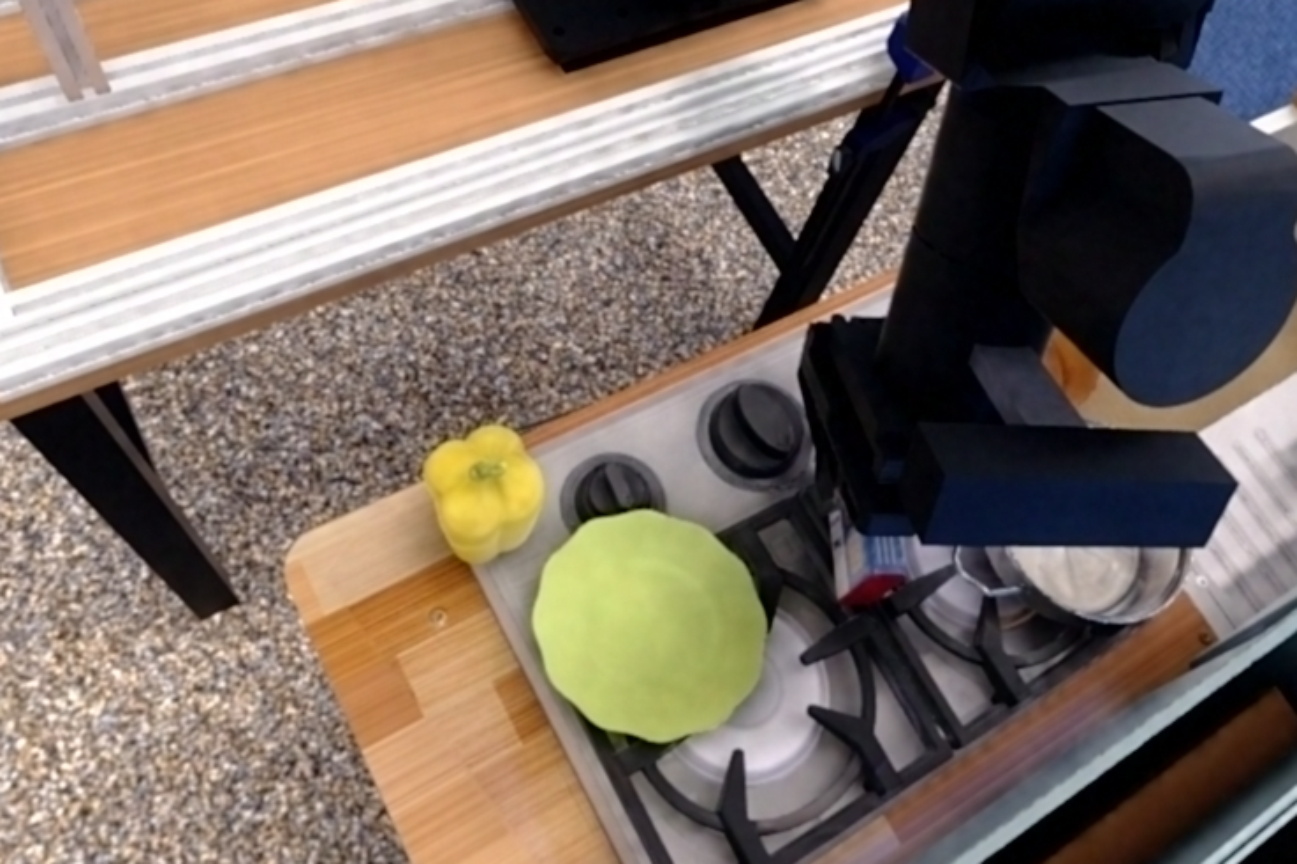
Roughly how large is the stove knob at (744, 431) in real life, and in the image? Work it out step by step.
Real span ≈ 4.7 cm
Endpoints: (707, 431), (804, 431)
Span in the image = 804 − 707 = 97 px
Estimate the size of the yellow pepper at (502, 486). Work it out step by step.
Real span ≈ 4.3 cm
Endpoints: (437, 513), (539, 471)
Span in the image = √((539 − 437)² + (513 − 471)²) = 110 px
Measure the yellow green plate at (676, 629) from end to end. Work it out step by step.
Real span ≈ 9.8 cm
Endpoints: (562, 547), (737, 705)
Span in the image = √((737 − 562)² + (705 − 547)²) = 236 px
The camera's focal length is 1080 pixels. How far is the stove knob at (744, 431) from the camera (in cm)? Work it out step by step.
Depth = focal length × real span / span in the image = 1080 × 4.7 / 97 = 52.3 cm
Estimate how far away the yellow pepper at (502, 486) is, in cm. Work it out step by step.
Depth = focal length × real span / span in the image = 1080 × 4.3 / 110 = 42.2 cm
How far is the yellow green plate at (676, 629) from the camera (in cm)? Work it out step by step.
Depth = focal length × real span / span in the image = 1080 × 9.8 / 236 = 44.8 cm
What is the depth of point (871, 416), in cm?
36.8
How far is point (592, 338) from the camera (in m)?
1.15
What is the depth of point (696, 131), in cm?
59.5
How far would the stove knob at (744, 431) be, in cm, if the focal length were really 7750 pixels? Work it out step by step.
Depth = focal length × real span / span in the image = 7750 × 4.7 / 97 = 375.5 cm
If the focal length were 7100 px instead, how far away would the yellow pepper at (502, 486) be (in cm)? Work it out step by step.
Depth = focal length × real span / span in the image = 7100 × 4.3 / 110 = 277.5 cm
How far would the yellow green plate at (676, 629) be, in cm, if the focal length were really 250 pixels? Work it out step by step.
Depth = focal length × real span / span in the image = 250 × 9.8 / 236 = 10.4 cm
